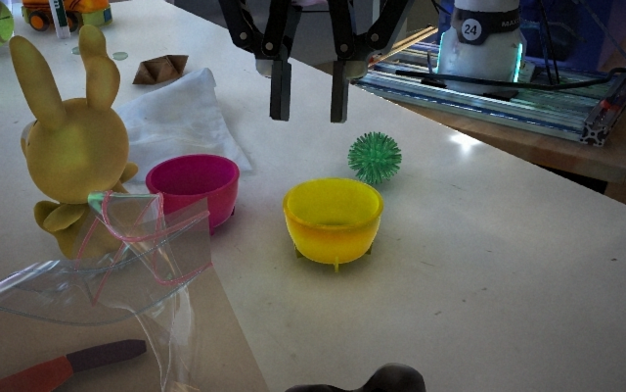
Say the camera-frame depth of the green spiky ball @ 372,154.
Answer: roughly 40.9 centimeters
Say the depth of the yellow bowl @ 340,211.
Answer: roughly 36.8 centimeters
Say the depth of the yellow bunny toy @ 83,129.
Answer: roughly 29.8 centimeters
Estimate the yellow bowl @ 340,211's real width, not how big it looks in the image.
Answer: roughly 5.6 centimeters
